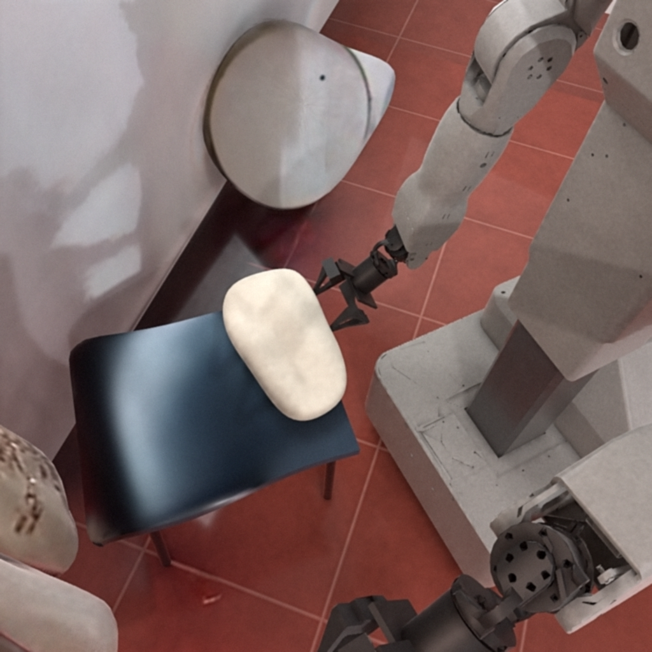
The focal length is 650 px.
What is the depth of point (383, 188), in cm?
203.3
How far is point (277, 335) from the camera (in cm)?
121.6
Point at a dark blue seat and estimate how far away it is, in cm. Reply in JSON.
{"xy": [153, 450], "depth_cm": 114.3}
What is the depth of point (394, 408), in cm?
136.0
